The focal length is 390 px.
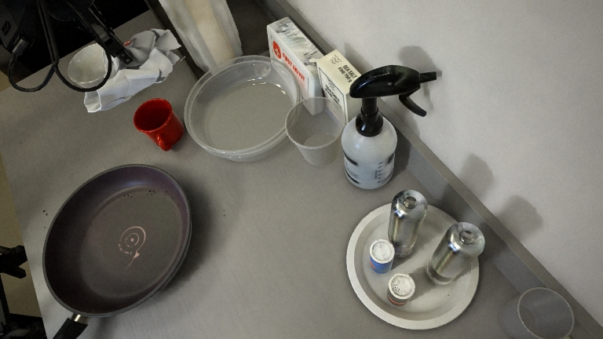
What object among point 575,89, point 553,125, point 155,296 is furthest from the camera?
point 155,296

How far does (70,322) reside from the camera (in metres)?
0.71

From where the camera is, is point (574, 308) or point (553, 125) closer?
point (553, 125)

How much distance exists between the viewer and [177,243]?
799 millimetres

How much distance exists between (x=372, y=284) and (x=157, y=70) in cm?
54.2

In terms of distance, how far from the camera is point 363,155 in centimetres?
67.2

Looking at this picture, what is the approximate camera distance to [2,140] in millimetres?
1008

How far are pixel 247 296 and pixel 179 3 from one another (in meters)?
0.60

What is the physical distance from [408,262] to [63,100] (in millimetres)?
969

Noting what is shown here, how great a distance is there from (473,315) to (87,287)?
29.12 inches

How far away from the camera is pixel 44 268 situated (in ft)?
2.50

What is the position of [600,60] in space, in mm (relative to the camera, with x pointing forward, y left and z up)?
(324, -250, 92)

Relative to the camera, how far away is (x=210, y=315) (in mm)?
729

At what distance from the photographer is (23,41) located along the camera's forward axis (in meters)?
0.51

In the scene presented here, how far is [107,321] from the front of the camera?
2.475 feet

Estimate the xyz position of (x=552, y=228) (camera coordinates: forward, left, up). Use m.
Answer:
(0.513, -0.333, -0.079)

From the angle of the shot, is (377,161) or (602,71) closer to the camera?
(602,71)
